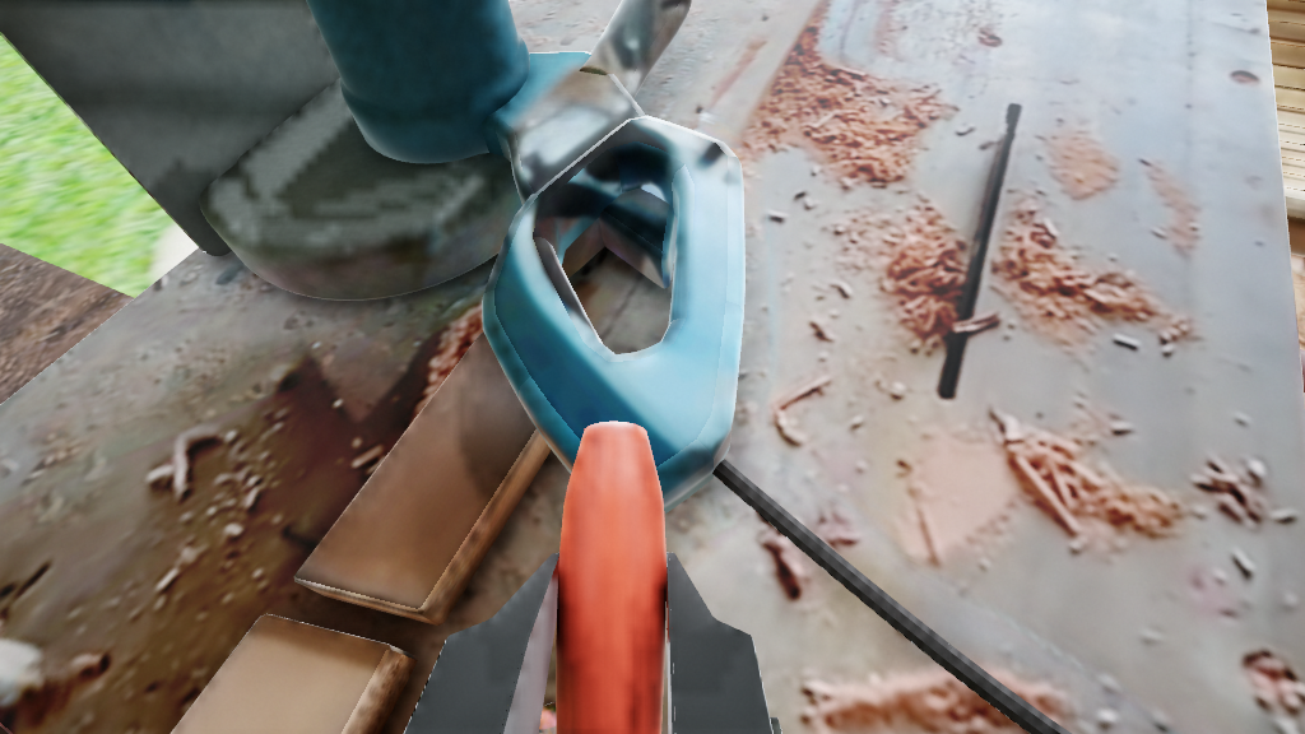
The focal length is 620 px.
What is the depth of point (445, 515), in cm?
22.2
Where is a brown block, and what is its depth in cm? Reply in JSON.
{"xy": [388, 561], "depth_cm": 21.4}
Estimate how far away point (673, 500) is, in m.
0.206
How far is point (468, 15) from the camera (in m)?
0.269
